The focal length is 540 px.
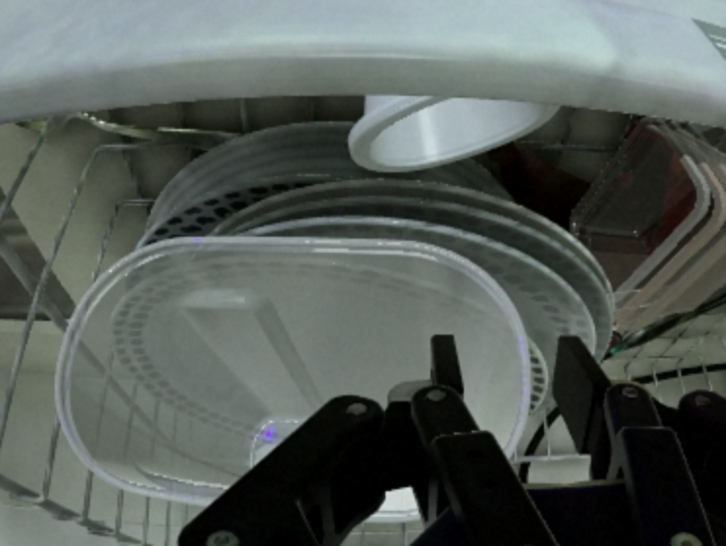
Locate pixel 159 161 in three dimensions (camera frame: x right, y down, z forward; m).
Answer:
(-0.120, -0.065, 0.295)

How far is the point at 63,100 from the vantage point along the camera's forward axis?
10.6 cm

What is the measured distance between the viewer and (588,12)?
0.389 ft

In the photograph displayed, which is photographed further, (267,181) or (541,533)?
(267,181)

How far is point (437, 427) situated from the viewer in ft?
0.351

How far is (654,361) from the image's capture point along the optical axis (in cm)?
51.4

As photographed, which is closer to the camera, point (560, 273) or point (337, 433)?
point (337, 433)

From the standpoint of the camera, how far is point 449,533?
3.17 inches

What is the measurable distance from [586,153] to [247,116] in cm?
19.1

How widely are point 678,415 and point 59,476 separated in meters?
0.553

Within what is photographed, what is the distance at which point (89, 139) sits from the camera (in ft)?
0.912

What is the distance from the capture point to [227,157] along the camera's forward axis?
271 mm

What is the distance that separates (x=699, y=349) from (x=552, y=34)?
521 millimetres

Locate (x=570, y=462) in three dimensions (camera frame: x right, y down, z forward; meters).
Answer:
(0.205, 0.191, 0.484)

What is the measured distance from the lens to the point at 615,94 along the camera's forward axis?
10.6cm

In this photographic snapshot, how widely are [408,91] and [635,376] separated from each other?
547 millimetres

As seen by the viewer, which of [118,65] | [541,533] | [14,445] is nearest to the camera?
[541,533]
